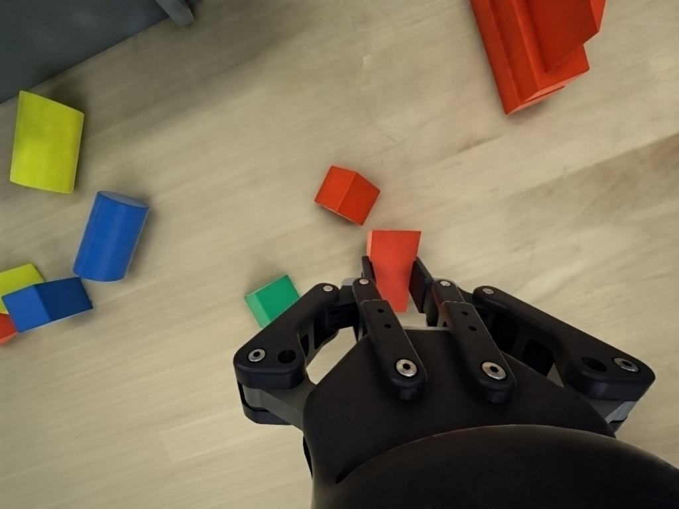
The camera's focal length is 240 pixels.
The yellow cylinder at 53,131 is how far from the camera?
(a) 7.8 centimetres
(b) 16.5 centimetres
(b)
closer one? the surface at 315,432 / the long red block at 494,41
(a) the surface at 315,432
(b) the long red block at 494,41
(a)
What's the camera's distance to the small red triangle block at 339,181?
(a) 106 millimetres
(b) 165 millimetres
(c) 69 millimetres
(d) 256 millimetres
(b)
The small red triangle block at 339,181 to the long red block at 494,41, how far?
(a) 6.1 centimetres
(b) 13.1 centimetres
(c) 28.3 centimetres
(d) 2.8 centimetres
(b)
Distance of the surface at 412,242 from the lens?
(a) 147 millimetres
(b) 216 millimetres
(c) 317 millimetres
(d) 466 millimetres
(a)
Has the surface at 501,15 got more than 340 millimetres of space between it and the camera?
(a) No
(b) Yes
(a)
